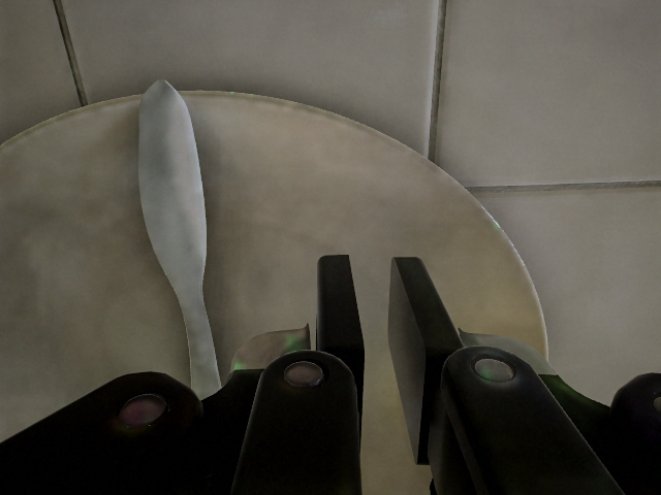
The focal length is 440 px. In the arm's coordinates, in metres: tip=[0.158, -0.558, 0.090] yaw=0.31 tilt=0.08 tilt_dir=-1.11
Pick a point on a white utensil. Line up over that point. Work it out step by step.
White utensil: pixel (160, 154)
Spot straight below the gripper: (354, 214)
Offset right in the image ≈ -0.053 m
Offset up in the image ≈ 0.024 m
Image right, in the arm's axes = (cos(yaw), sin(yaw)) = (cos(0.31), sin(0.31)) = (0.952, 0.305)
Image up, in the arm's axes = (-sin(yaw), cos(yaw)) = (-0.305, 0.952)
Move = offset right × image right + offset up × image up = -0.053 × (0.952, 0.305) + 0.024 × (-0.305, 0.952) = (-0.058, 0.007) m
Target = tip + move = (0.158, -0.558) + (-0.058, 0.007) = (0.100, -0.551) m
Distance to move = √((-0.058)² + 0.007²) = 0.058 m
Lined up already (within 0.02 m)? 0.058 ≥ 0.02, so no
